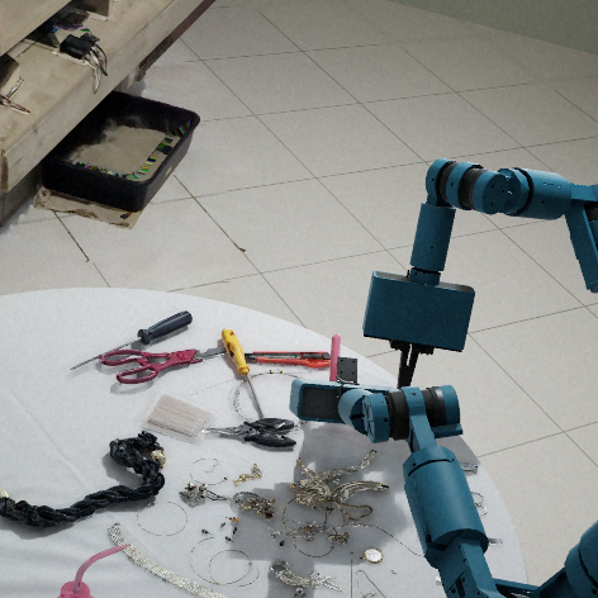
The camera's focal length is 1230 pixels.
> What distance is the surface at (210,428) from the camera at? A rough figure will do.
1.7 metres.
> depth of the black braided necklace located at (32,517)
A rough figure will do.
1.5 metres.
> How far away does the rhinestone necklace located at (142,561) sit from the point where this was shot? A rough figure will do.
1.5 metres.
